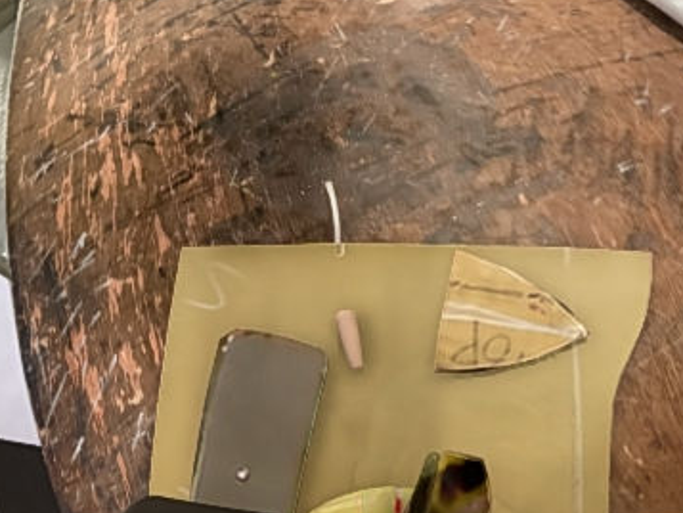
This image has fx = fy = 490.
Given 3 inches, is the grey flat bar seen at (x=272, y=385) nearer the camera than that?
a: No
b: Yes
a: No
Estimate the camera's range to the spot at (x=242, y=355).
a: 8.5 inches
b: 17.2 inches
a: 8.5 inches
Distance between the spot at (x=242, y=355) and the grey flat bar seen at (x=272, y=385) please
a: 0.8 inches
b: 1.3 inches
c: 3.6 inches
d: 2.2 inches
a: 0.8 inches
